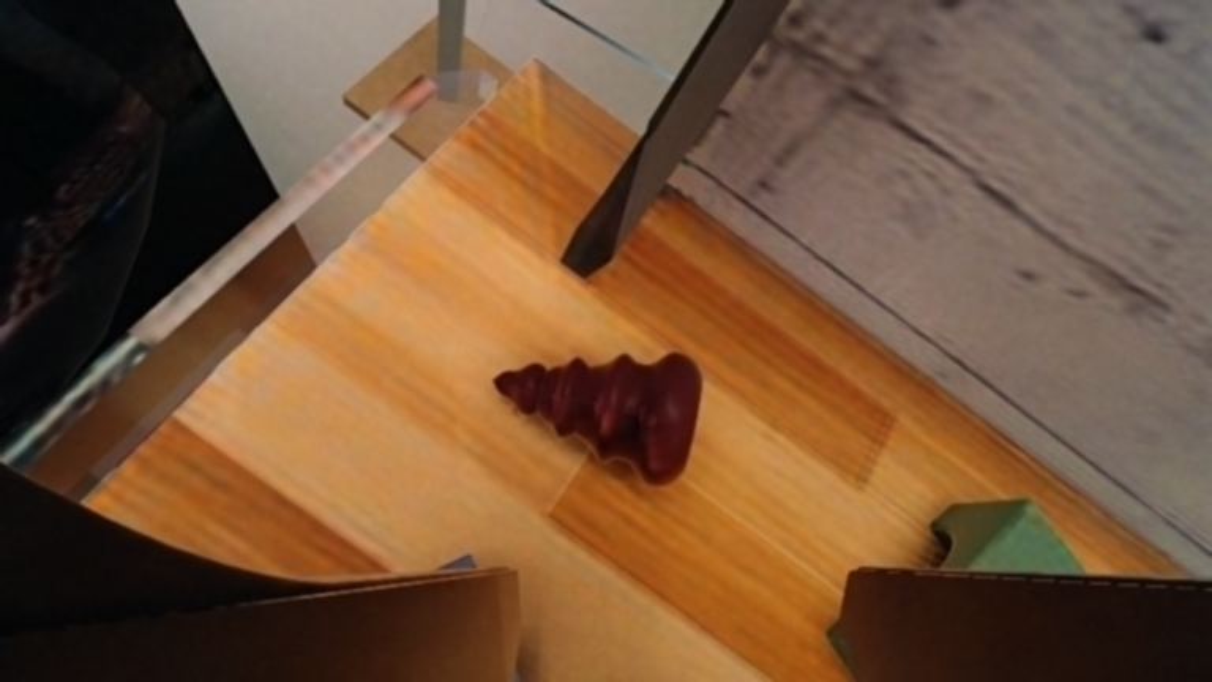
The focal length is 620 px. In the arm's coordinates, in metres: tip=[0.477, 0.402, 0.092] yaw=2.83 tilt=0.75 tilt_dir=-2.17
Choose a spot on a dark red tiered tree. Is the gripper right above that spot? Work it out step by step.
Dark red tiered tree: pixel (668, 403)
Where the gripper would land: (583, 571)
Gap right in the image ≈ 0.012 m
Gap up in the image ≈ 0.038 m
Image right, in the arm's axes = (cos(yaw), sin(yaw)) = (cos(2.83), sin(2.83)) = (-0.952, 0.307)
Image up, in the arm's axes = (-sin(yaw), cos(yaw)) = (-0.307, -0.952)
Move = gap right × image right + gap up × image up = 0.012 × (-0.952, 0.307) + 0.038 × (-0.307, -0.952) = (-0.023, -0.032) m
Goal = tip + move = (0.477, 0.402) + (-0.023, -0.032) = (0.454, 0.370) m
Distance to move = √((-0.023)² + (-0.032)²) = 0.039 m
Lined up (within 0.02 m)? 0.039 ≥ 0.02, so no
